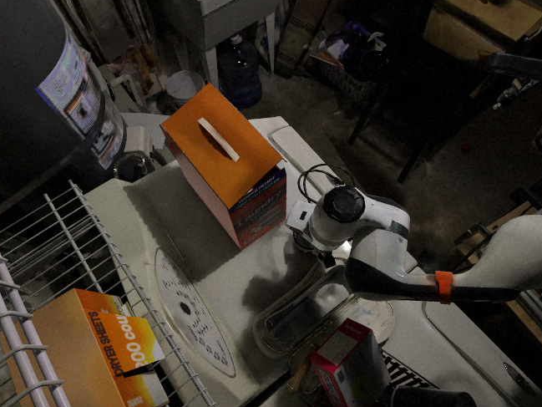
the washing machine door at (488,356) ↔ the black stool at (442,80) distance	1.18 m
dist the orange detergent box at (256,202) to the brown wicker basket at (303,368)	0.35 m
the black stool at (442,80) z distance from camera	1.54 m
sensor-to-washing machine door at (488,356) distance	0.87 m
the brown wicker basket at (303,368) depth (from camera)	0.69 m
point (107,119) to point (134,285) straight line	0.68 m
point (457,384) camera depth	0.81 m
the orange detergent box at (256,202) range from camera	0.77 m
